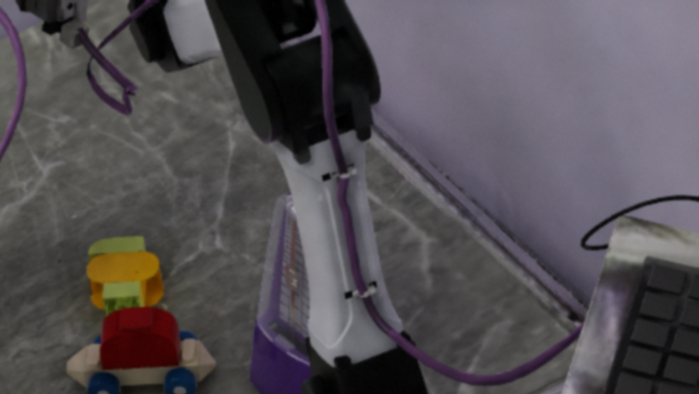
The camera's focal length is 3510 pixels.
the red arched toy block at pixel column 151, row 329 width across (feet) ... 0.2
